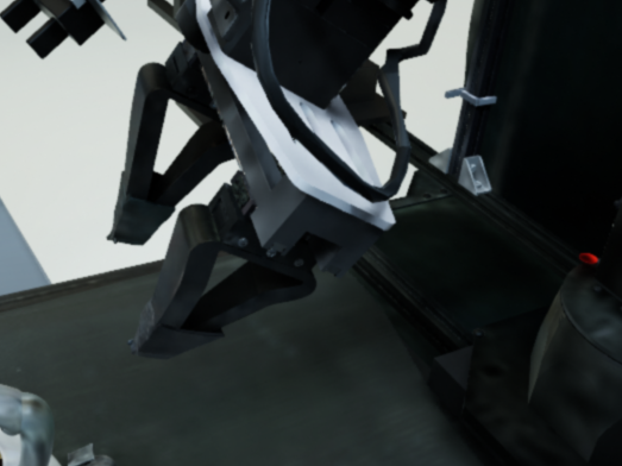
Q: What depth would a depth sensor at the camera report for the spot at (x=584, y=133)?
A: 694 millimeters.
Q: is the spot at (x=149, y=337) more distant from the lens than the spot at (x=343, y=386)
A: Nope.
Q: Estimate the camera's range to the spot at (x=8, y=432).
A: 367 millimeters.
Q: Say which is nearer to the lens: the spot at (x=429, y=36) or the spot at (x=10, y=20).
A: The spot at (x=429, y=36).
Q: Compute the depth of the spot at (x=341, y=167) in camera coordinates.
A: 217 millimeters.
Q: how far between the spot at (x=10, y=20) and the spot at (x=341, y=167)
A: 604 millimeters.
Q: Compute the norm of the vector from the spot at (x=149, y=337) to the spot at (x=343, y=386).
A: 288 millimeters.
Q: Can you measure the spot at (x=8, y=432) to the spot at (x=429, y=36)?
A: 256 millimeters.
